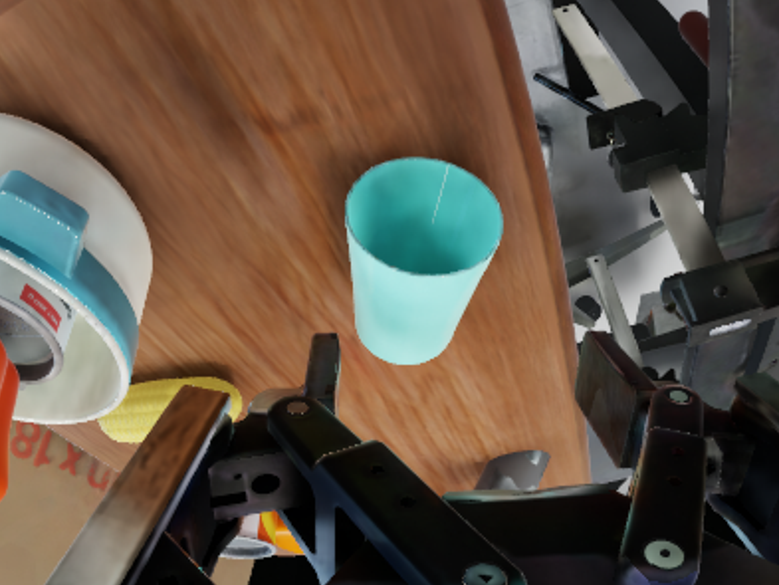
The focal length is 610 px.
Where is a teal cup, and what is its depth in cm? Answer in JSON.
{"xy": [399, 217], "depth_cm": 21.7}
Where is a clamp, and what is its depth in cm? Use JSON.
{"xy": [645, 143], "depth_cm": 26.5}
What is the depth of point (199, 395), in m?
0.114
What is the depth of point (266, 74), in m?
0.177
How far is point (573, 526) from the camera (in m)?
0.083
